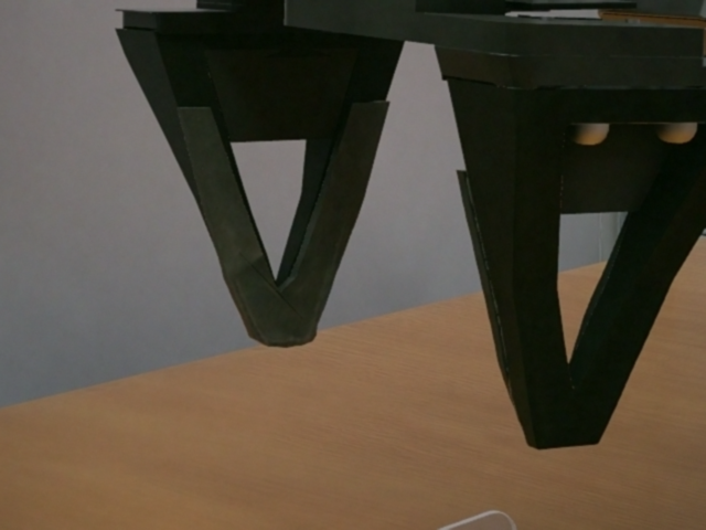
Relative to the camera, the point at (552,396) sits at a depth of 383 millimeters.
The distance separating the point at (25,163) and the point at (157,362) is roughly 105 millimeters.
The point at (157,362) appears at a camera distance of 829 millimeters.
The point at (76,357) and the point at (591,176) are 451 millimeters apart.
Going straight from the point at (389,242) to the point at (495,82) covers 570 millimeters.
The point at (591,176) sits 376 millimeters from the camera.
